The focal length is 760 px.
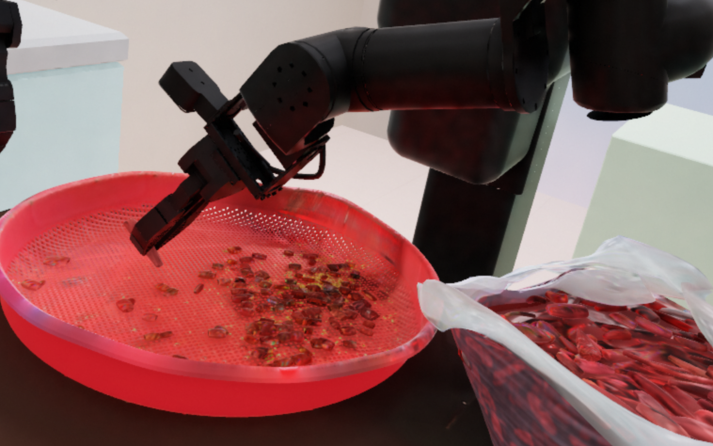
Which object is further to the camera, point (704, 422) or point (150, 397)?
point (150, 397)

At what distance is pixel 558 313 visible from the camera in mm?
758

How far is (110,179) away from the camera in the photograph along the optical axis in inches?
40.60

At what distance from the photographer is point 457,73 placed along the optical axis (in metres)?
0.622

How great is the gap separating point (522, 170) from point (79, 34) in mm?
933

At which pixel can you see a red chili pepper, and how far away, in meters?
(593, 352), 0.692 meters

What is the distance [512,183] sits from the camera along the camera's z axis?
44.15 inches

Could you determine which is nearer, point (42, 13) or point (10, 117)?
point (10, 117)

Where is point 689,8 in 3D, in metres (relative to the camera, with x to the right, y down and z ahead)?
(0.266, -0.171, 0.603)

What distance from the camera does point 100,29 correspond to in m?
1.572

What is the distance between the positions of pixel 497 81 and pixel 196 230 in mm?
584

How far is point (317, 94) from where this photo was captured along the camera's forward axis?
66.0cm

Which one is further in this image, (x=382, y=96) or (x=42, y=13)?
(x=42, y=13)

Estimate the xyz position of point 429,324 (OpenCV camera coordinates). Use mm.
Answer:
(79, 109, 815)

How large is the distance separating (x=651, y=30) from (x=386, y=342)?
0.460m

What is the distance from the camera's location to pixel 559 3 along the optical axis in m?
0.867

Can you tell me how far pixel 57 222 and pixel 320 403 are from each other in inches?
18.01

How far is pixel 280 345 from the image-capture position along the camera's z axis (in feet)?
2.732
